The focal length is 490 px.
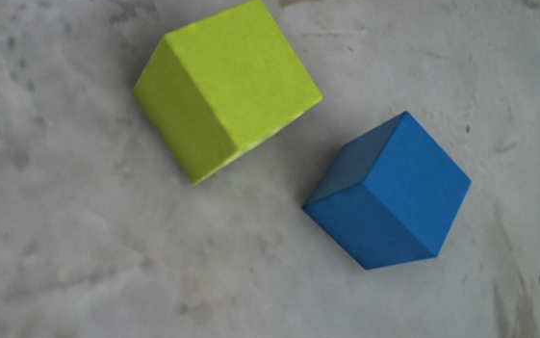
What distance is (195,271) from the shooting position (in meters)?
0.125

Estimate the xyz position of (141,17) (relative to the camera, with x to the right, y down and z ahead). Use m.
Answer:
(-0.035, -0.041, 0.139)

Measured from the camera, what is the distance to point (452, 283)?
0.549 ft

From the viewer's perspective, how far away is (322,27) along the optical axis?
17.3 centimetres

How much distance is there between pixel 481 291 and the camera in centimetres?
17.3

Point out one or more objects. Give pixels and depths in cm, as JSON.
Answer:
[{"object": "lime green cube", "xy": [196, 87], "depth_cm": 10.7}, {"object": "blue cube", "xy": [400, 191], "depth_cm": 12.7}]

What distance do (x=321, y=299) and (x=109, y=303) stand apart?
60mm

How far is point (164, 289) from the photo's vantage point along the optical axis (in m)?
0.119

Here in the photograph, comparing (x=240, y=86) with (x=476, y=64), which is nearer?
(x=240, y=86)

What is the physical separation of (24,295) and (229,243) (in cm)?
5.1

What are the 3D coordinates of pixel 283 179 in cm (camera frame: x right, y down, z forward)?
(0.4, 0.3, 14.6)

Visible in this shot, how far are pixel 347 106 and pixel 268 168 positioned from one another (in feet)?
0.133

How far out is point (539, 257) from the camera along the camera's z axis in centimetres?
19.5

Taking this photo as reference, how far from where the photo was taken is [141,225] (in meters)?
0.122

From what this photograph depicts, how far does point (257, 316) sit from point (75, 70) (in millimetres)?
79

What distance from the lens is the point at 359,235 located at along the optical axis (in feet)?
0.455

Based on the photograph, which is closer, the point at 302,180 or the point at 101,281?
the point at 101,281
